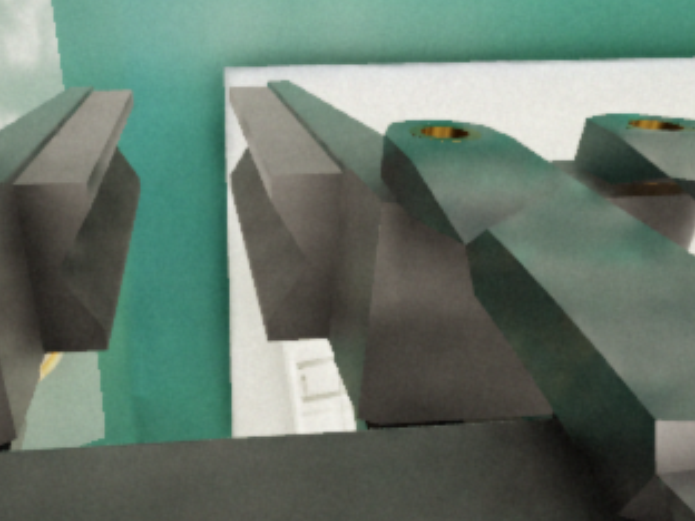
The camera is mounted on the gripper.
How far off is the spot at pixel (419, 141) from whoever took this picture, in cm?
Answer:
4.7 cm
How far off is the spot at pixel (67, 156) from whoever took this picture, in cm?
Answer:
5.6 cm
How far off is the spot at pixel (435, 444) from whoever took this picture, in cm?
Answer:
2.3 cm
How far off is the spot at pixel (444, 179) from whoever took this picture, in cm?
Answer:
4.0 cm
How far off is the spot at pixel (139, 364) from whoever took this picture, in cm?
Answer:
21.4 cm
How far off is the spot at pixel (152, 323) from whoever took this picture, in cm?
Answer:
20.7 cm
